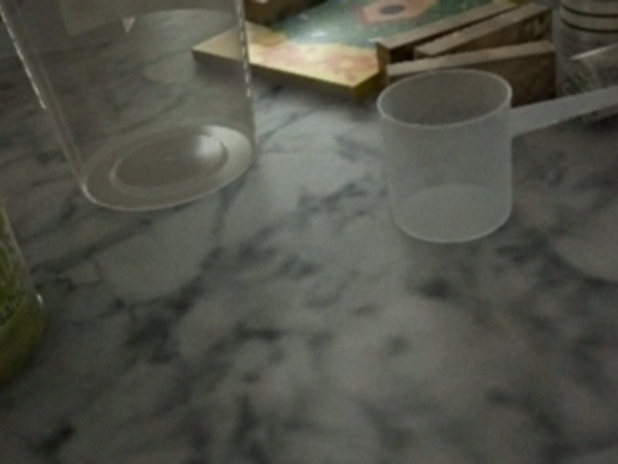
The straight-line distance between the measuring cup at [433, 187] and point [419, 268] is 0.029 meters.
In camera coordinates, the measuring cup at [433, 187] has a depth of 0.295 meters.
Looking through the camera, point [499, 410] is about 0.238 meters away.
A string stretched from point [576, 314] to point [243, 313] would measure 0.109 meters.
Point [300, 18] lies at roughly 0.513 meters from the camera.
